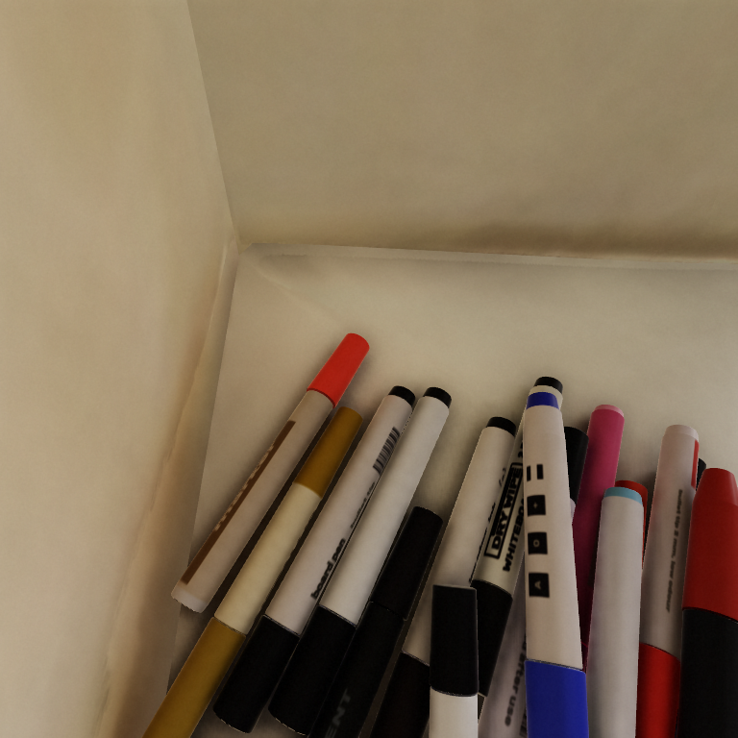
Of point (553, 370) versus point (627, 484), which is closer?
point (627, 484)

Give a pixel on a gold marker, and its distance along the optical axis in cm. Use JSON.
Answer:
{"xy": [235, 615], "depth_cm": 14.8}

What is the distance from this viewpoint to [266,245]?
25.9 centimetres

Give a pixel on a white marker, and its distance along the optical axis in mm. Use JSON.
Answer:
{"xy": [610, 653], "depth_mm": 143}

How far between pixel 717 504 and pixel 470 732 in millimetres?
124

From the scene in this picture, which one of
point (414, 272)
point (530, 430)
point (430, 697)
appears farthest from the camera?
point (414, 272)

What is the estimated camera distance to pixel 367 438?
0.19 meters

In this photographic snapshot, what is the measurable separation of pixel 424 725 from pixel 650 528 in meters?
0.12

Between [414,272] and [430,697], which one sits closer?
[430,697]

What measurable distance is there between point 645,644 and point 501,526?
0.06 metres

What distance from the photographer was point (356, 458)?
18.3 cm

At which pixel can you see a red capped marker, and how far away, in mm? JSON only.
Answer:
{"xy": [217, 543], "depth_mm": 159}

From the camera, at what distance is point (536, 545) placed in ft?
0.52

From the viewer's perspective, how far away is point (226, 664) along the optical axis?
144 mm

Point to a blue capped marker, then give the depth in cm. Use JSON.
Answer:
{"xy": [553, 570], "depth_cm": 15.0}

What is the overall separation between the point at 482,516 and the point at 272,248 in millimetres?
190

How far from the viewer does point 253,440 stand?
196mm

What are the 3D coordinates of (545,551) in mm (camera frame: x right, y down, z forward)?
(64, 66, 154)

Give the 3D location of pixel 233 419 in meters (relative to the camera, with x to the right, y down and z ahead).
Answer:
(-0.063, 0.024, 0.200)

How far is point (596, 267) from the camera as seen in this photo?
0.924 ft

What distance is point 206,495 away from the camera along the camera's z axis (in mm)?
181
